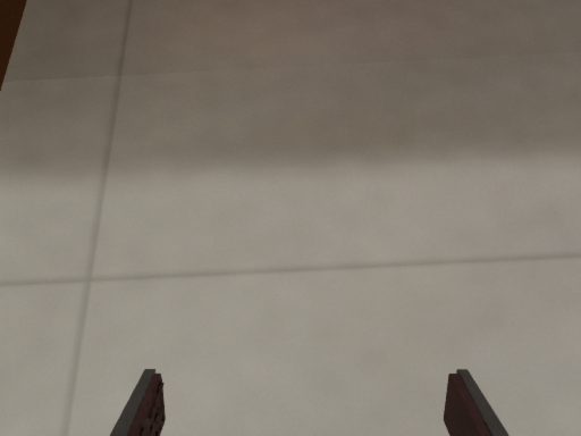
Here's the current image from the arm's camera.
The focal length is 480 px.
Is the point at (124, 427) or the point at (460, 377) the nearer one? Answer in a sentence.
The point at (124, 427) is closer.
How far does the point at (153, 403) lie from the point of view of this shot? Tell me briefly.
About 149 millimeters from the camera.
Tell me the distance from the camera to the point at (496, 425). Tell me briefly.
Around 135 millimeters.
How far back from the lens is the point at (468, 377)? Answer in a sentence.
The camera is 155 millimeters from the point at (468, 377).
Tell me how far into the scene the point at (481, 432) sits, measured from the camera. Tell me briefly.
134 millimeters, roughly.
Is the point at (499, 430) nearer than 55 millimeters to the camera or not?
nope
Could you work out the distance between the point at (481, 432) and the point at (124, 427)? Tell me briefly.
Roughly 100 millimeters.
